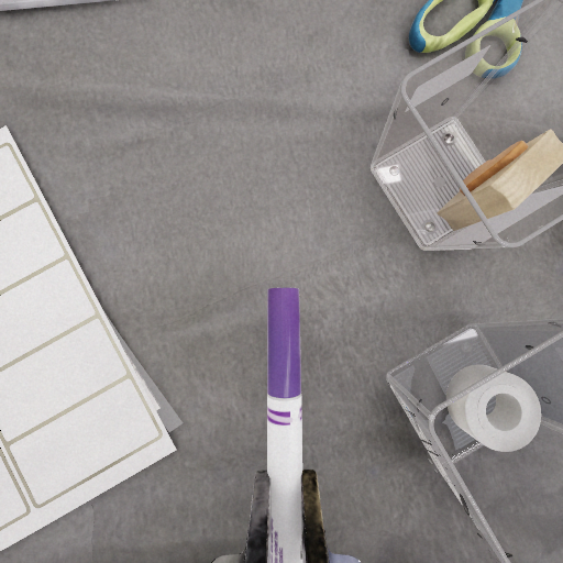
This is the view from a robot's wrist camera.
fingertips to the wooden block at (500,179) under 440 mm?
Yes.
